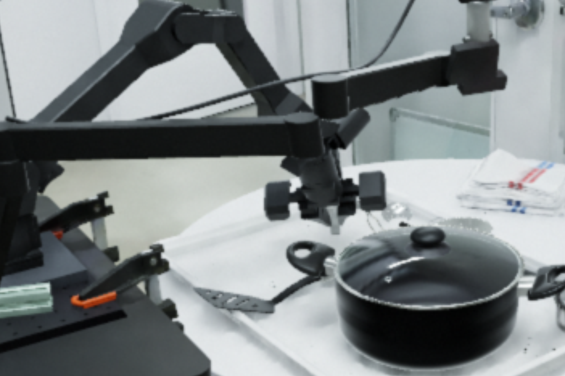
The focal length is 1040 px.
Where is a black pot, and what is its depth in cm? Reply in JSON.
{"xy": [364, 328], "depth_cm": 129.7}
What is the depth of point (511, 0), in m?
2.107
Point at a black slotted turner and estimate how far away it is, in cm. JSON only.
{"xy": [229, 306], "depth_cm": 142.8}
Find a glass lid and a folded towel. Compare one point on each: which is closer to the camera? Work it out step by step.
Glass lid: at (446, 282), depth ≈ 127.8 cm
Folded towel: at (523, 183), depth ≈ 175.3 cm
Compare the depths: 127.8 < 175.3
Answer: glass lid
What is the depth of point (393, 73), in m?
0.728
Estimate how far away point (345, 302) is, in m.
1.317
